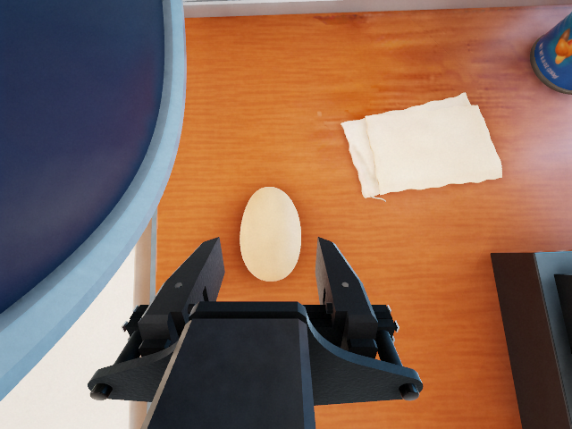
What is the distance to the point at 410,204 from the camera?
19.2cm

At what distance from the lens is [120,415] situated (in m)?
0.172

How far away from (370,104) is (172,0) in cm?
16.1

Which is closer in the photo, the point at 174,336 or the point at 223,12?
the point at 174,336

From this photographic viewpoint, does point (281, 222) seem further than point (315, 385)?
Yes

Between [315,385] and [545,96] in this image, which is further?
[545,96]

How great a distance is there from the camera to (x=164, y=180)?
89mm

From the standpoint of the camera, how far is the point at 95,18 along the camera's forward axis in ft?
0.245

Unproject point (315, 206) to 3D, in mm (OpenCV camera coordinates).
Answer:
(24, -6, 190)

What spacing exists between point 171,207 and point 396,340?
0.203 meters

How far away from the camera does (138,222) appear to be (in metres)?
0.071

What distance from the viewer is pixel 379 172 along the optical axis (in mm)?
191

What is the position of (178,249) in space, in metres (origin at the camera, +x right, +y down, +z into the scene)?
(-0.085, 0.028, 0.182)

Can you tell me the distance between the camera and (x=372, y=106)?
0.677ft

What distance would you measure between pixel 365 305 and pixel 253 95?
195mm

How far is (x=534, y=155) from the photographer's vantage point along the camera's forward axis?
201mm

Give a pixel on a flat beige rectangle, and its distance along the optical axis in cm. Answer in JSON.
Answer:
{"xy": [392, 147], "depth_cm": 19.5}

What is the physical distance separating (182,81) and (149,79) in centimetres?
1.9
